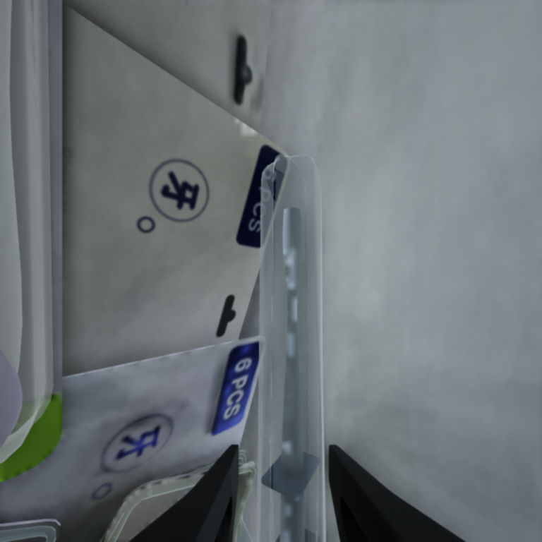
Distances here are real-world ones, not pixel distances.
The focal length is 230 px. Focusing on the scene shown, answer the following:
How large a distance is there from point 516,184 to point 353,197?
52mm

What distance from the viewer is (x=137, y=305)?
0.094 metres

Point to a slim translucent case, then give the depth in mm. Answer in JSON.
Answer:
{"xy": [301, 387], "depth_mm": 85}

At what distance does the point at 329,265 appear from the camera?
112 mm

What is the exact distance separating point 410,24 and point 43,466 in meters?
0.197

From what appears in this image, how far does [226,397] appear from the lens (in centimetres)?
10.5

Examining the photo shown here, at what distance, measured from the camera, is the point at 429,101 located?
8.7 cm

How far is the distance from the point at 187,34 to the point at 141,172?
60 millimetres

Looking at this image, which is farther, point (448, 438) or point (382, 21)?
point (382, 21)

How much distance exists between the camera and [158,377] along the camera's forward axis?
7.9 centimetres

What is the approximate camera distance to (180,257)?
98 millimetres

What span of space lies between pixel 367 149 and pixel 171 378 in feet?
0.400

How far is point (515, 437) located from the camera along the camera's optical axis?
0.064 m

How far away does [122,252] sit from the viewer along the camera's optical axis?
0.083m

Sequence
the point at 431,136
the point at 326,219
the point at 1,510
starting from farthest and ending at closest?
the point at 326,219 → the point at 431,136 → the point at 1,510

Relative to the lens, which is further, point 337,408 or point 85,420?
point 337,408

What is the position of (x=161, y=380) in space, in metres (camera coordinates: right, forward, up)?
(-0.038, 0.080, -0.038)

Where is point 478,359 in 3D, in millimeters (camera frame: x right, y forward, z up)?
(63, 71, -27)
